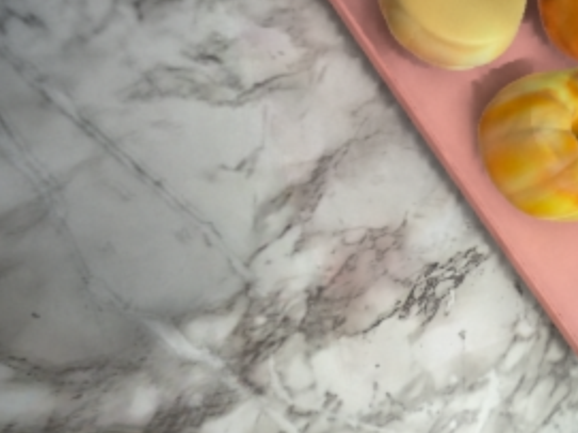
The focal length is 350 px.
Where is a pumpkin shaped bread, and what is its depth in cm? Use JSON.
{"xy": [555, 129], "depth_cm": 18.4}
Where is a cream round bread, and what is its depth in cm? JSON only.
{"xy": [463, 11], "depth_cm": 17.6}
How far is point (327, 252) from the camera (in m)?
0.189
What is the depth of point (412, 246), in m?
0.201
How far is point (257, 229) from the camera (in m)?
0.181
